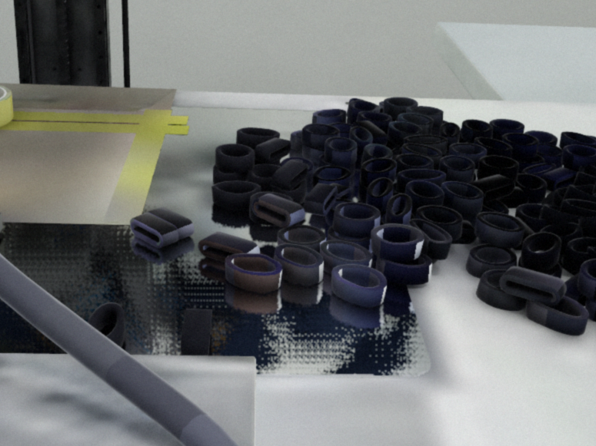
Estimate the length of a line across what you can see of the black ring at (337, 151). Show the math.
True span ≈ 2.7 cm
Edge pixels: (324, 151), (356, 151)
Span in the image = 356 - 324 = 32 px
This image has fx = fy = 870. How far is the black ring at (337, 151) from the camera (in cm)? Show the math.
Depth = focal length · true span / span in the image = 870 · 2.7 / 32 = 73.4 cm
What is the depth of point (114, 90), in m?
0.940
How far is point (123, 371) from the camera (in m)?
0.286
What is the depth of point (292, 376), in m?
0.470
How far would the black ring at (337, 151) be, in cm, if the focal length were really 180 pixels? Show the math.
Depth = focal length · true span / span in the image = 180 · 2.7 / 32 = 15.2 cm
